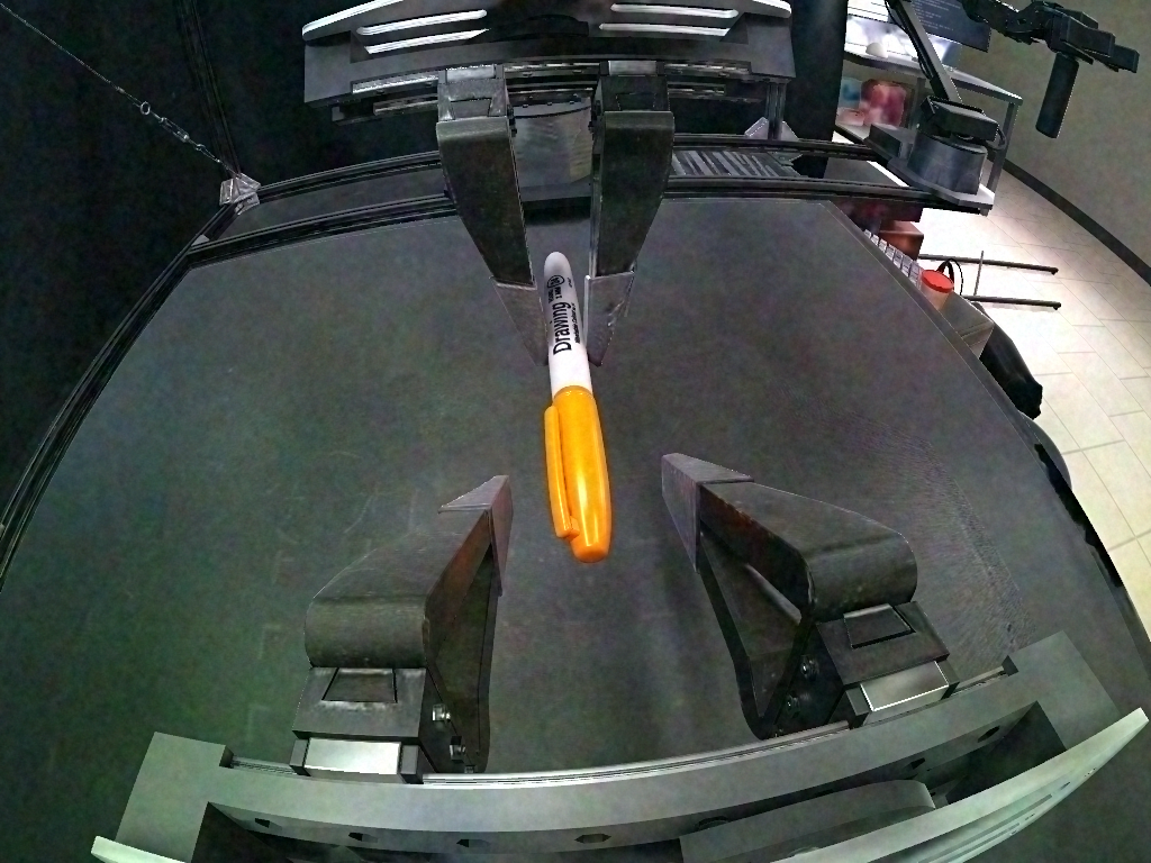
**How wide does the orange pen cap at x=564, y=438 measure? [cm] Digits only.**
1.5

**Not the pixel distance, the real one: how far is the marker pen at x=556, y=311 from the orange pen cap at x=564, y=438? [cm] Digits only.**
5.8

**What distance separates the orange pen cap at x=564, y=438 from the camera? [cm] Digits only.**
14.1

